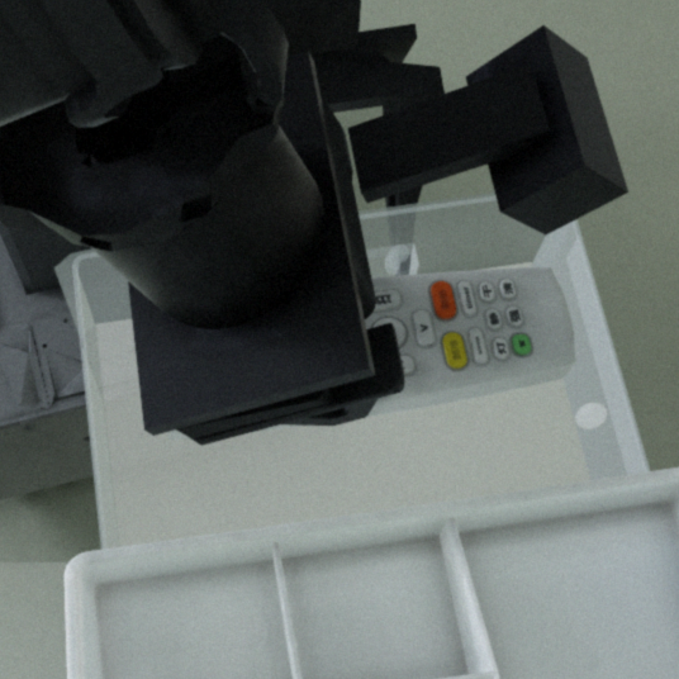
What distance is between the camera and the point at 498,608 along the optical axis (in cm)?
37.8

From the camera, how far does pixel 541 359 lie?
0.395 m

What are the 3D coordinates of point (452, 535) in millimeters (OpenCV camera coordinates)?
(37, 65, 366)

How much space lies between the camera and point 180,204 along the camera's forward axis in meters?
0.241

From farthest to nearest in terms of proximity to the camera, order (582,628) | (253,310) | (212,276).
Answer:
1. (582,628)
2. (253,310)
3. (212,276)

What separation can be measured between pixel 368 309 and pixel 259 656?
12.9 centimetres

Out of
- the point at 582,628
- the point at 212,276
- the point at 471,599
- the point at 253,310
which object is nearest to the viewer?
the point at 212,276

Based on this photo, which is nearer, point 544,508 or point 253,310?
point 253,310

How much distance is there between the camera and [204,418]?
0.298m

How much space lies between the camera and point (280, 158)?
0.273 m

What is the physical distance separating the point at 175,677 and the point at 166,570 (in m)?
0.036

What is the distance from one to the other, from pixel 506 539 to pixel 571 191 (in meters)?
0.148

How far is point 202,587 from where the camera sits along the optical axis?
37.4 centimetres

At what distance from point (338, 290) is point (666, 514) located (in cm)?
16.9

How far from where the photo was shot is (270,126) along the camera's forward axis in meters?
0.241

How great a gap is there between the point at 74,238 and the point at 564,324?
206 millimetres

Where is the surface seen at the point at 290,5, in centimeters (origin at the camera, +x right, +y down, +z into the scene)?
(-1.7, -11.4, 38.6)

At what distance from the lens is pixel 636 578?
386mm

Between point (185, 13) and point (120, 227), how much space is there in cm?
5.5

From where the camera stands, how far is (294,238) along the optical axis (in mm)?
287

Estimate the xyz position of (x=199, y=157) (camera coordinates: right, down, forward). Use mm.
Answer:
(-31, -40, 243)

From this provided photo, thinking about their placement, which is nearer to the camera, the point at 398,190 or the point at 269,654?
the point at 398,190
